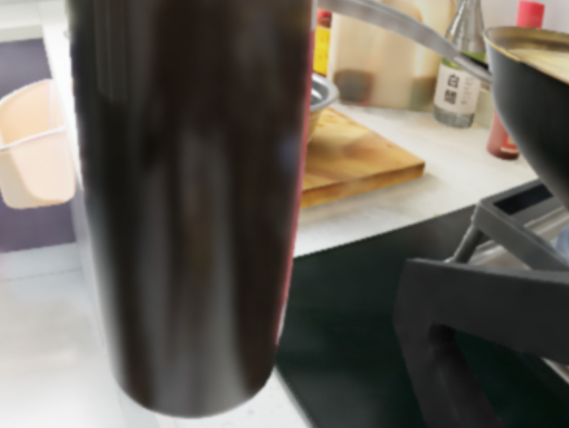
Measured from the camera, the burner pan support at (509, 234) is 29.3 centimeters away.
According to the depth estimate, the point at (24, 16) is 123.9 centimeters from the camera.
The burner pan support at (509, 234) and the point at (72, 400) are 107.2 centimeters apart.
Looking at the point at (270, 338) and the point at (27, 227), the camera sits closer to the point at (270, 338).
